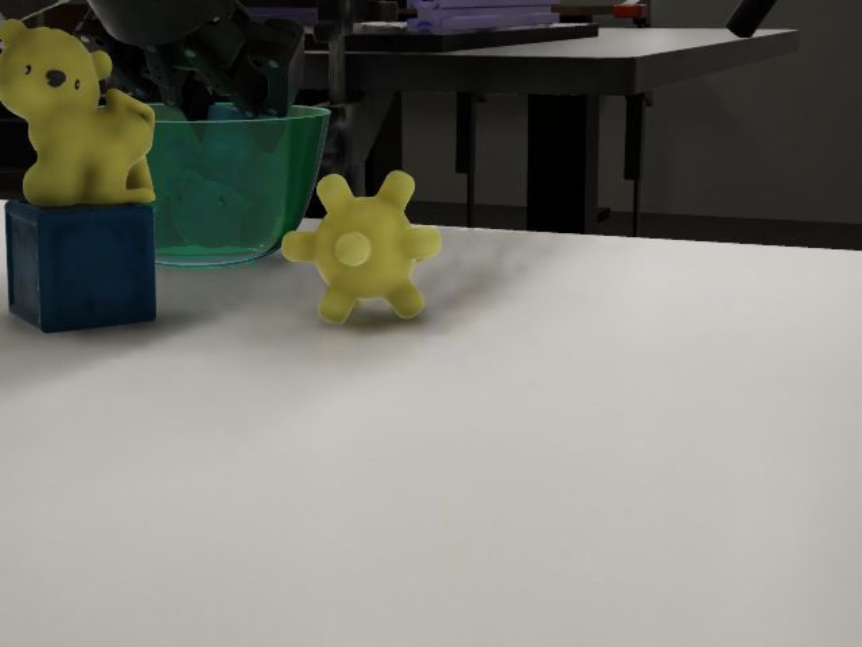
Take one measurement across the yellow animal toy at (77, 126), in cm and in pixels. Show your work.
Physical span ≈ 7.5 cm
Endpoints: (77, 39), (77, 203)
Span in the image = 203 - 39 = 164 px
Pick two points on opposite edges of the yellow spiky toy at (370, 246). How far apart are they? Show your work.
Physical span ≈ 7.8 cm
Endpoints: (281, 252), (441, 242)
Span in the image = sqrt((441 - 281)^2 + (252 - 242)^2) = 160 px
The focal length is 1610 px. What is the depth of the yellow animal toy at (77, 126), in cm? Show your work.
Distance = focal length * physical span / span in the image = 1610 * 7.5 / 164 = 73.6 cm
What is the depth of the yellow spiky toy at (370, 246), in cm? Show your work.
Distance = focal length * physical span / span in the image = 1610 * 7.8 / 160 = 78.5 cm
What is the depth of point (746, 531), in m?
0.463
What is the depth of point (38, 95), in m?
0.722
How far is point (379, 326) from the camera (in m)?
0.745
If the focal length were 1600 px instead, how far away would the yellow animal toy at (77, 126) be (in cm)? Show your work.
Distance = focal length * physical span / span in the image = 1600 * 7.5 / 164 = 73.2 cm
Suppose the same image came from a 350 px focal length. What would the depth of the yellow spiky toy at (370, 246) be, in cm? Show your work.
Distance = focal length * physical span / span in the image = 350 * 7.8 / 160 = 17.1 cm
